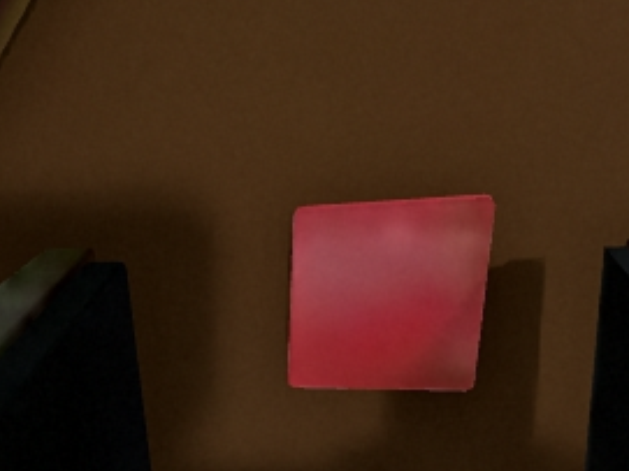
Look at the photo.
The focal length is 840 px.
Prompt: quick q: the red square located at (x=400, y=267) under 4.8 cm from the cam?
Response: No.

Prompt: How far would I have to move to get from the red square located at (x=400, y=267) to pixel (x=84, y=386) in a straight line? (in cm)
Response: 4 cm.

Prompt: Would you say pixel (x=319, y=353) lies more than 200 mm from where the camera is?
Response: No.

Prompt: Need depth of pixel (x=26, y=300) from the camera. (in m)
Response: 0.06 m.

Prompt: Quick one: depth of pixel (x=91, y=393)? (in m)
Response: 0.06 m.

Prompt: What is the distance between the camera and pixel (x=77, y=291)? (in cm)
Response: 7 cm.

